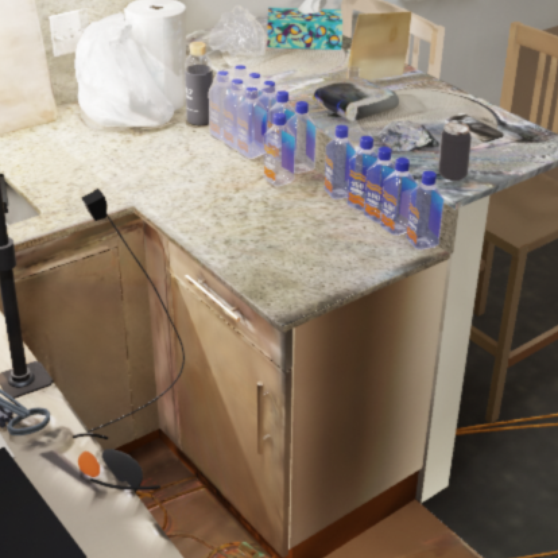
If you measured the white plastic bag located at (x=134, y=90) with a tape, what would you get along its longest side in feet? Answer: It comes to about 1.0 ft.
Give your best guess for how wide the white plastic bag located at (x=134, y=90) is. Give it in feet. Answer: About 0.7 ft, judging by the image.
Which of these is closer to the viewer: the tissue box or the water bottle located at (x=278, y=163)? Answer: The closer one is the water bottle.
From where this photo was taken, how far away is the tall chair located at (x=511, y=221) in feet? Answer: About 9.0 ft.
